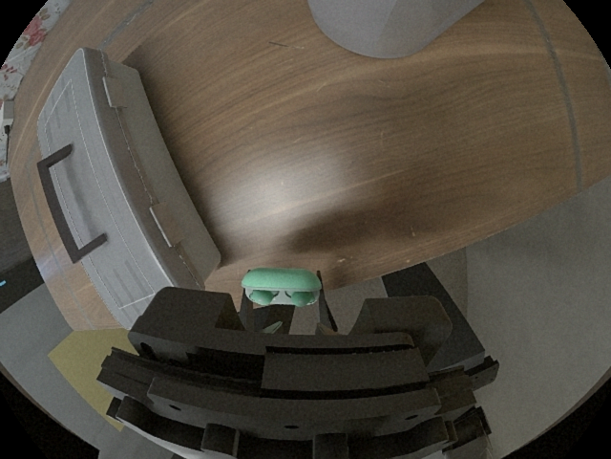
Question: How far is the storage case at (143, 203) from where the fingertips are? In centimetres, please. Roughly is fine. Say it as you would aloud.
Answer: Sixteen centimetres

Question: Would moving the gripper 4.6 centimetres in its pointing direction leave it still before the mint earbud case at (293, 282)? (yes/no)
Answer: No

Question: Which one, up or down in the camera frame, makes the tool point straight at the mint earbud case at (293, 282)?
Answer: Up

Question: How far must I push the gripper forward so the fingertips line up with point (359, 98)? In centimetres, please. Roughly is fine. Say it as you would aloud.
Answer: Thirteen centimetres

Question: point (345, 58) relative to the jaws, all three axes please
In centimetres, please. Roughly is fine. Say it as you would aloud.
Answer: Right four centimetres, then up nineteen centimetres, then forward fourteen centimetres

